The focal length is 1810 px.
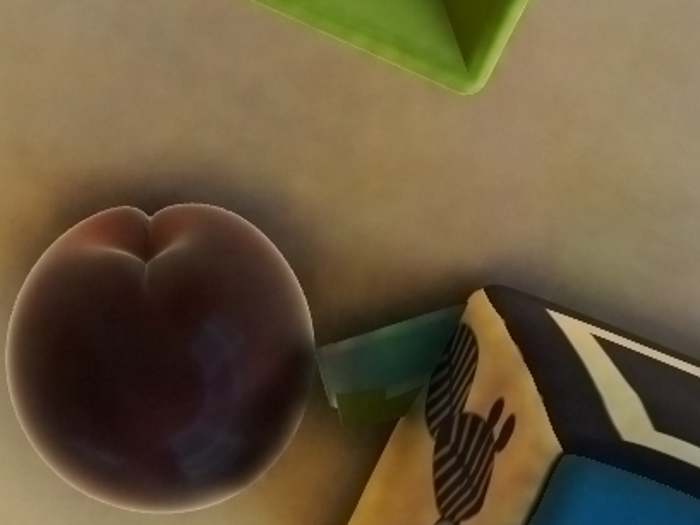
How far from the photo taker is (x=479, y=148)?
1.118 feet

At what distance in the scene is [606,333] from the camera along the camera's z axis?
0.337 m

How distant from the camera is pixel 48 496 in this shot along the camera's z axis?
355 mm

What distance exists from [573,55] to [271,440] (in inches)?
3.60

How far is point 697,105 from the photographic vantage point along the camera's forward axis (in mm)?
342

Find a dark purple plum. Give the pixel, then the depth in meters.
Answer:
[194, 357], 0.292 meters

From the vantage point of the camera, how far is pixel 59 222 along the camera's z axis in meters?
0.337

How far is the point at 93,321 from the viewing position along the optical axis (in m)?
0.294

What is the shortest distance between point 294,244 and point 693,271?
76 millimetres

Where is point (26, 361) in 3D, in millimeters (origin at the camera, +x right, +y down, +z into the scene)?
(-54, 17, 301)

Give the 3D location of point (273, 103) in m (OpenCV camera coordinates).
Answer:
(-0.014, -0.029, 0.334)

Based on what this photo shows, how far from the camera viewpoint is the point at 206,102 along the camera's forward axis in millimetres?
333

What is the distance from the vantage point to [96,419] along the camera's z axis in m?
0.293

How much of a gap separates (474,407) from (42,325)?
77 millimetres

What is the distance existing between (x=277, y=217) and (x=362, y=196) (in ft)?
0.054
